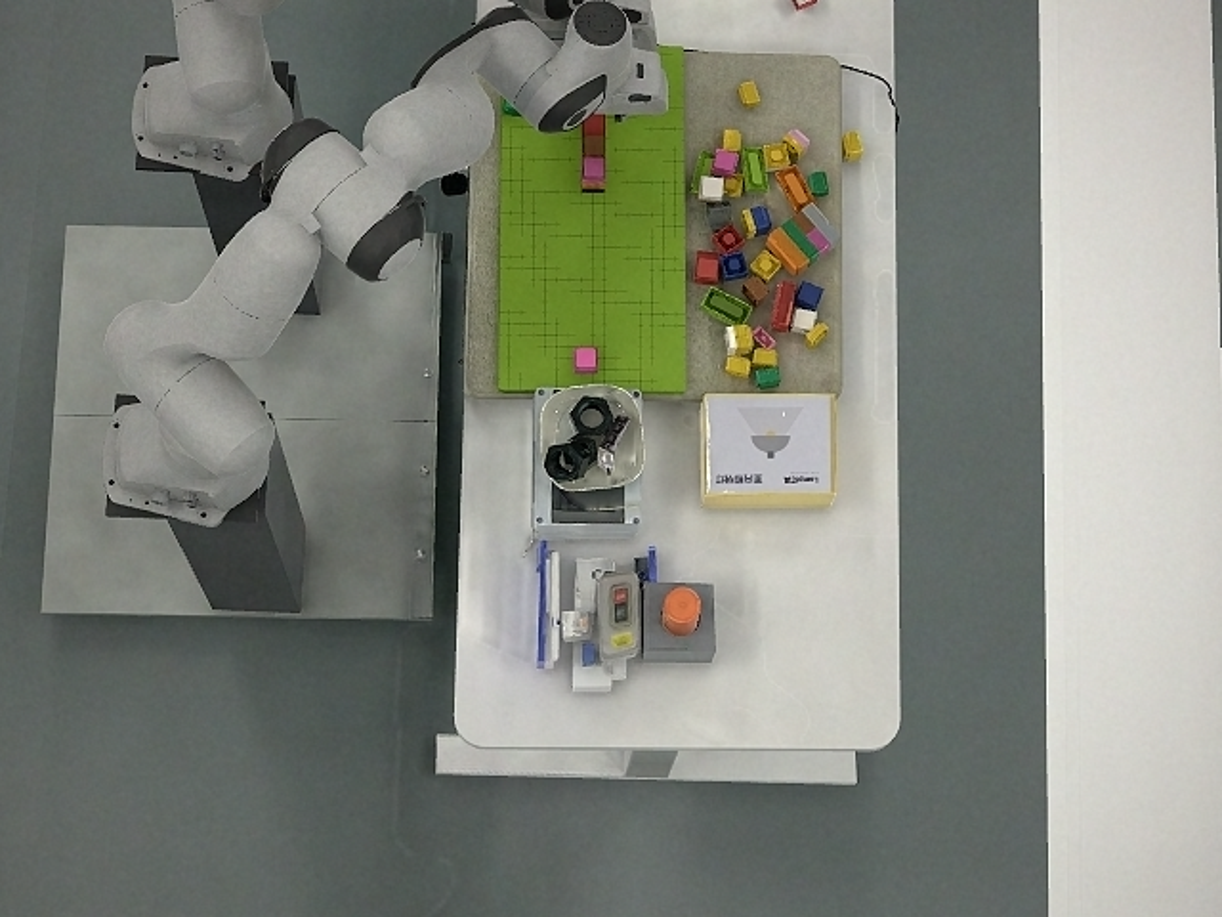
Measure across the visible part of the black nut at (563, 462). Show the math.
Physical size ~ 6.1 cm
Edges: (544, 466), (589, 457)
Apparent size = sqrt((589 - 544)**2 + (466 - 457)**2) = 46 px
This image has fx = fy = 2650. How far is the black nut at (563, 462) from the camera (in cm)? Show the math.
Distance = focal length * physical size / apparent size = 2650 * 6.1 / 46 = 351.4 cm
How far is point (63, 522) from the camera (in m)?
4.240
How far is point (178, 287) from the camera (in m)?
4.352
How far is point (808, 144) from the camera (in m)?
3.670
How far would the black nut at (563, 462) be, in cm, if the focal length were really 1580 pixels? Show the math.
Distance = focal length * physical size / apparent size = 1580 * 6.1 / 46 = 209.5 cm
